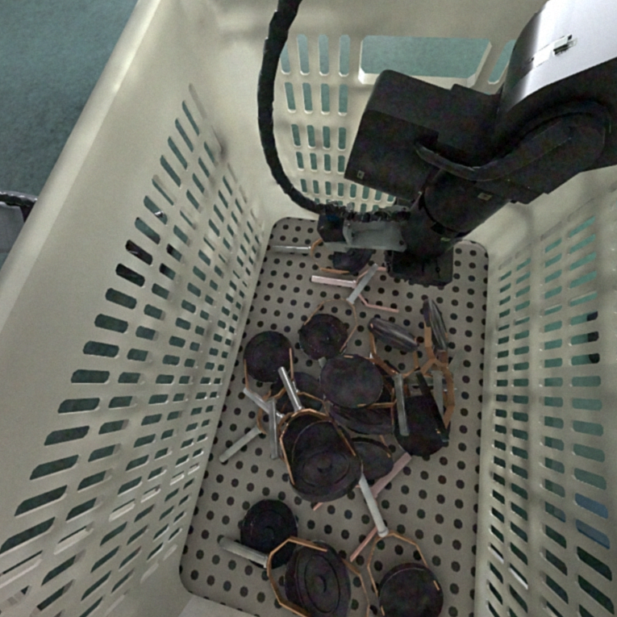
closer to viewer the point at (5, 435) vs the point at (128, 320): The point at (5, 435).
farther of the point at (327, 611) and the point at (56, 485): The point at (327, 611).
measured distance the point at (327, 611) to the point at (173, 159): 42 cm.
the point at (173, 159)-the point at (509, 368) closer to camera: The point at (173, 159).
